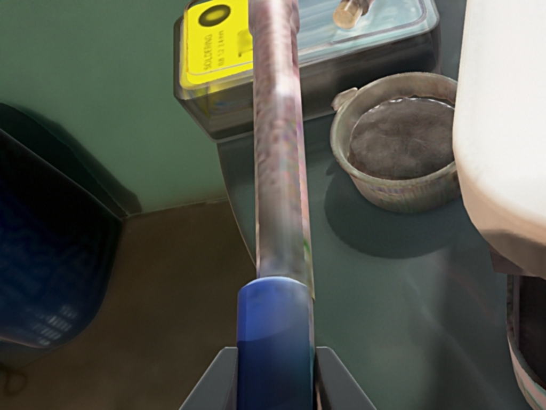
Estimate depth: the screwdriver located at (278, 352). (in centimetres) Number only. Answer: 11.3
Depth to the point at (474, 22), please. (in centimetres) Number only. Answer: 16.2
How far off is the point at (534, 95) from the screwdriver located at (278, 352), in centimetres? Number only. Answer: 8.3
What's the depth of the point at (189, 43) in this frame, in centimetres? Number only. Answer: 38.6
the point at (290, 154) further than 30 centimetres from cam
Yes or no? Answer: No.
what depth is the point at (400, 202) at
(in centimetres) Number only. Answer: 31.4
